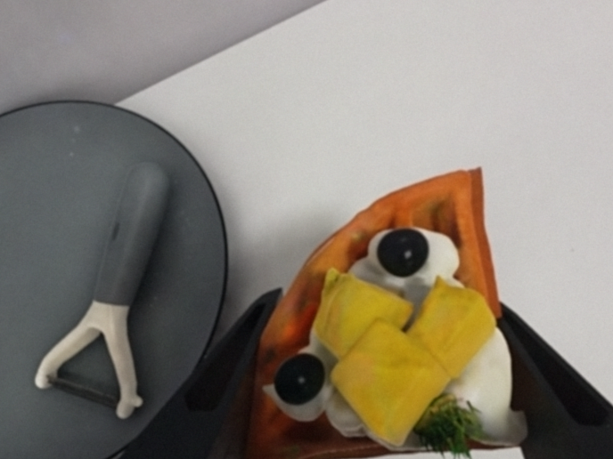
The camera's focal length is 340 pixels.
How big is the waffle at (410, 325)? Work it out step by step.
Physical size ≈ 7.3 cm
Opposite edges: (258, 352), (500, 310)
Apparent size = √((500 − 258)² + (352 − 310)²) = 246 px
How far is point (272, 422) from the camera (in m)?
0.092
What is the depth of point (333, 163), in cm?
22.5
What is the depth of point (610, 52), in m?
0.228
